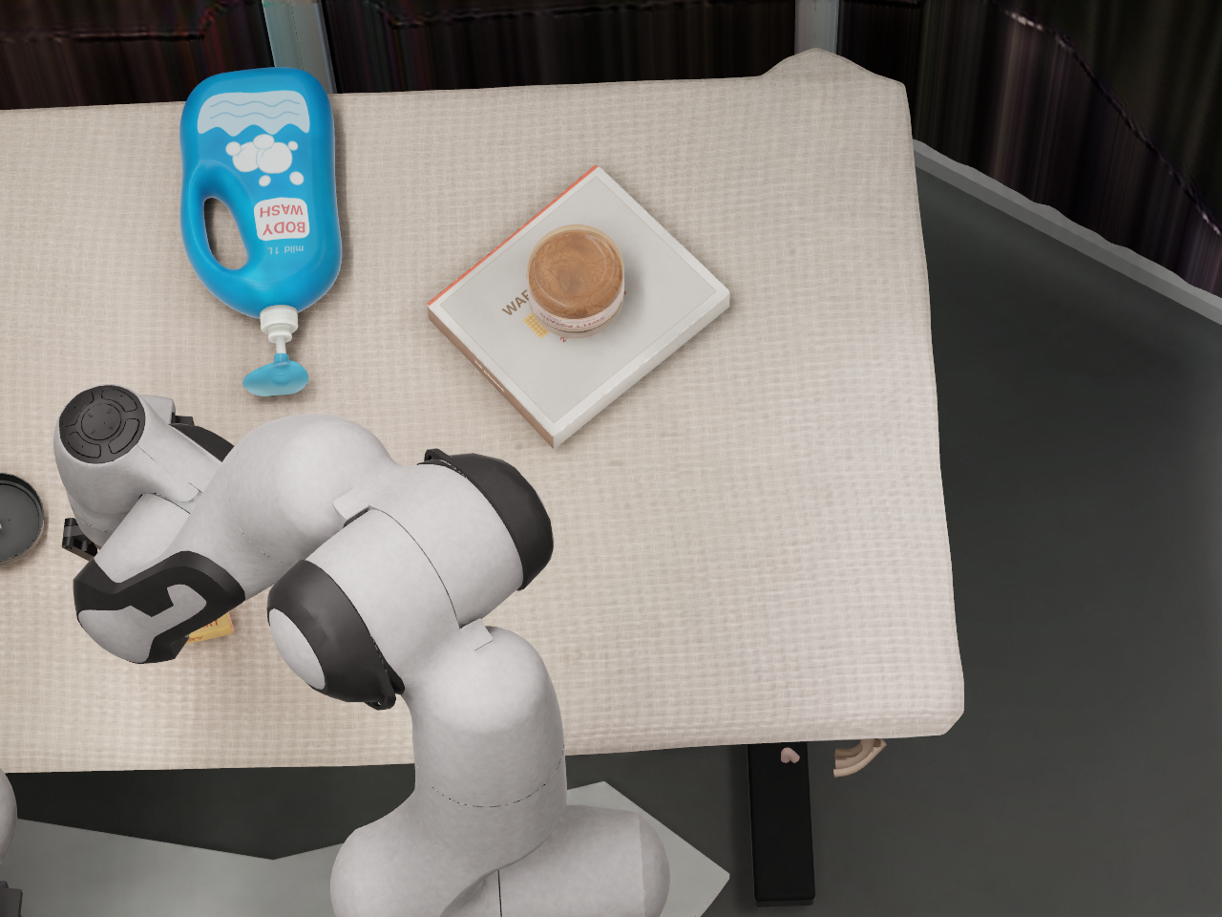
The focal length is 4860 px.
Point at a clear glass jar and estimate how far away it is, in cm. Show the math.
Location: (581, 278)
Opposite edges: (575, 224), (575, 331)
Size in pixels = 331 - 224 = 107 px
Physical size ≈ 9.1 cm
Distance from the camera = focal length × physical size / size in pixels = 4860 × 9.1 / 107 = 413.3 cm
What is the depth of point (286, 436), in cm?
350.8
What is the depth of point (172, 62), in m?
4.743
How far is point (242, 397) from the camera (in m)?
4.209
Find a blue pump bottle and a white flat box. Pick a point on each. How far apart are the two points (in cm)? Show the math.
Blue pump bottle: at (232, 133), depth ≈ 423.3 cm
White flat box: at (641, 330), depth ≈ 419.5 cm
Gap across the image ≈ 39.5 cm
Depth gap = 423.3 - 419.5 = 3.8 cm
Straight-line distance = √(gap across the image² + depth gap²) = √(39.5² + 3.8²) = 39.7 cm
